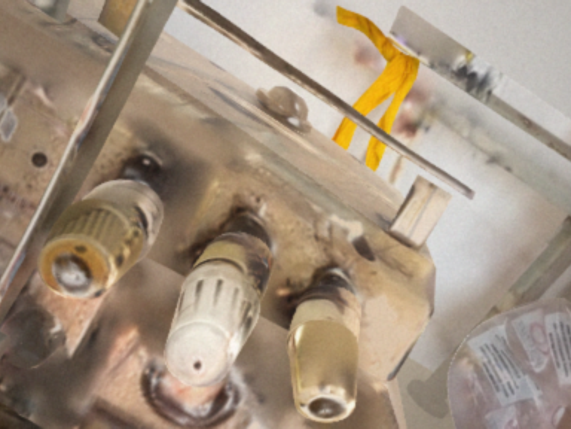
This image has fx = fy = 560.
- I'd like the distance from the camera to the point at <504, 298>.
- About 52.2 cm.
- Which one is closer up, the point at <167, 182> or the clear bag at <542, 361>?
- The point at <167, 182>.
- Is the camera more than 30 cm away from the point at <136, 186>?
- No.
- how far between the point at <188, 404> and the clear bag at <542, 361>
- About 38.7 cm.
